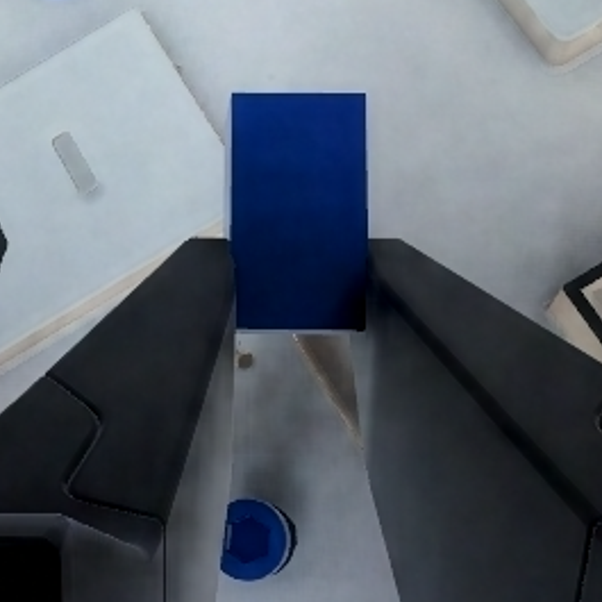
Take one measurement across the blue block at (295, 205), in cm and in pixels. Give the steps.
Physical size ≈ 2.1 cm
Opposite edges: (295, 93), (295, 333)
Apparent size = 333 - 93 = 240 px
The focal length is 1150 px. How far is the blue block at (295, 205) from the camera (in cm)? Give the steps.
Depth = focal length · physical size / apparent size = 1150 · 2.1 / 240 = 10.1 cm
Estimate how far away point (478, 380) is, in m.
0.073
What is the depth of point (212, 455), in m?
0.080
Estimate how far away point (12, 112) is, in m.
0.237
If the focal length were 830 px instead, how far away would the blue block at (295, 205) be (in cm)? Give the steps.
Depth = focal length · physical size / apparent size = 830 · 2.1 / 240 = 7.3 cm
